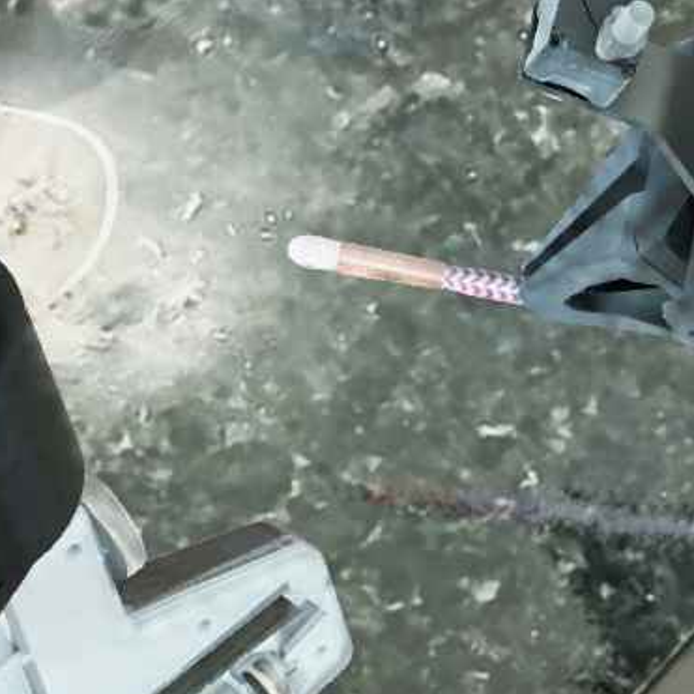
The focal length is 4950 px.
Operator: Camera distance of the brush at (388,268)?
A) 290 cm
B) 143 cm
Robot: B
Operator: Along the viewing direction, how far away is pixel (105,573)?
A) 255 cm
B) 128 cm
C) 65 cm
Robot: B
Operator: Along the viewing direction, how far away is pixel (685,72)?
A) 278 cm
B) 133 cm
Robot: B
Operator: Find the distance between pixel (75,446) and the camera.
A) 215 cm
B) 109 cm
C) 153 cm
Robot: B
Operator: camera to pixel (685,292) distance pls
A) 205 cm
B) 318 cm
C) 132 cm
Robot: C
